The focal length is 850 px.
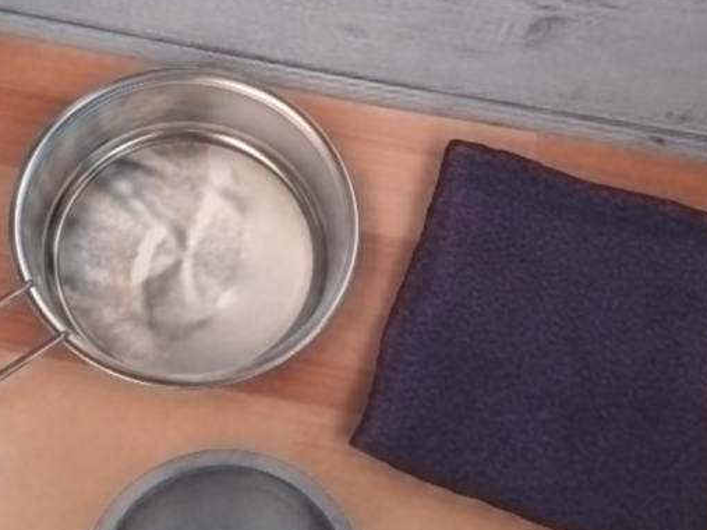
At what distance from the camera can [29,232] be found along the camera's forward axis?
0.768 ft

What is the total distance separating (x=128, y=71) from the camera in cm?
28.3

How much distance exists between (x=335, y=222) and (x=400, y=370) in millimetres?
48

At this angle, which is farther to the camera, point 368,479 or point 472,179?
point 472,179

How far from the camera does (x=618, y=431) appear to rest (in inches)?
10.14

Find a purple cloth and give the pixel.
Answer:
[520,410]

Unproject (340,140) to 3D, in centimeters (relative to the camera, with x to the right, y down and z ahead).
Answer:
(-0.5, -4.1, 28.7)

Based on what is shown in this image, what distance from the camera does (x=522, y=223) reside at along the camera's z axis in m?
0.278

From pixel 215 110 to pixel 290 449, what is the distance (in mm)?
108

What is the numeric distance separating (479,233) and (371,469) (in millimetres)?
81

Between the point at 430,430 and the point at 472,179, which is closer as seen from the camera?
the point at 430,430

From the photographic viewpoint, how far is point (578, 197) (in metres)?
0.284

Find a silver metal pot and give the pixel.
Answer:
(156,288)

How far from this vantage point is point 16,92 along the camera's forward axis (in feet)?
0.894

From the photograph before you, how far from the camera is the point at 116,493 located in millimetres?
233

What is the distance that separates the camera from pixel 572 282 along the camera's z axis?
0.896 feet

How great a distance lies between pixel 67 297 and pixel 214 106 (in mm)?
75

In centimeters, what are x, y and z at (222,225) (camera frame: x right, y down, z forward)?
(-4.2, -1.3, 26.8)

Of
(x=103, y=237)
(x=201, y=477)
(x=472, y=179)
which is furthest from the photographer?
(x=472, y=179)
